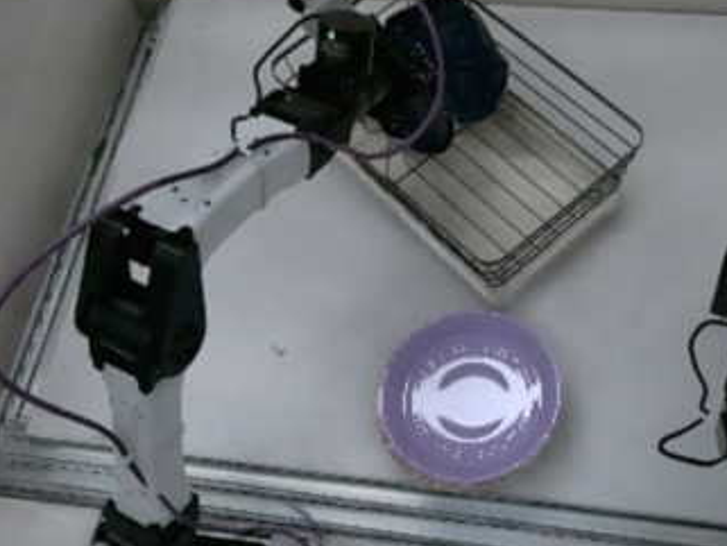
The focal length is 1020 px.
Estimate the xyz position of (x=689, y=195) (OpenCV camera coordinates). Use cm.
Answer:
(40.5, -9.6, 124.7)

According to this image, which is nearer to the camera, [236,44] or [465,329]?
[465,329]

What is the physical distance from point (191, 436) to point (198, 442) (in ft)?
0.041

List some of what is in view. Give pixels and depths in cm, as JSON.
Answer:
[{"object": "purple plate", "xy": [451, 372], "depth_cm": 115.7}]

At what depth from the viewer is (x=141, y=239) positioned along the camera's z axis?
2.784 feet

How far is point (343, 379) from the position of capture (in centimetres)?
121.1

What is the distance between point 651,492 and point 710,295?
250 mm

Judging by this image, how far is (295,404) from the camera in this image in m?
1.206

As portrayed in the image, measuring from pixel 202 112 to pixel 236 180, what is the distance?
22.47 inches

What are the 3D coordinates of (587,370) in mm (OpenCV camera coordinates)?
(259, 111, 1164)

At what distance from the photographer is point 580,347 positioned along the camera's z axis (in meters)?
1.178

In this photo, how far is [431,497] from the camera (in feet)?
3.734

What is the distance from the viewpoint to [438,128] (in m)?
1.268

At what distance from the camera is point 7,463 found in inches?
49.02

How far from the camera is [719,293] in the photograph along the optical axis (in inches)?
41.78

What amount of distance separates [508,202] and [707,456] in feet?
1.288
